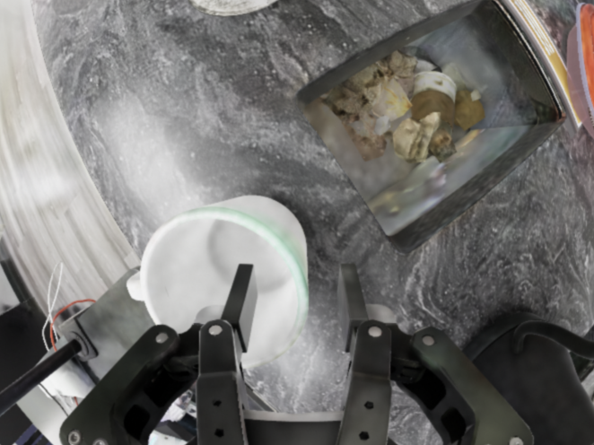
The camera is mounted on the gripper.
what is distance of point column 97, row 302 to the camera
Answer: about 37cm
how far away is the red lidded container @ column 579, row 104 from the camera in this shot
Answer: about 15cm
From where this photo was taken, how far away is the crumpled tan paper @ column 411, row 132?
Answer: about 35cm
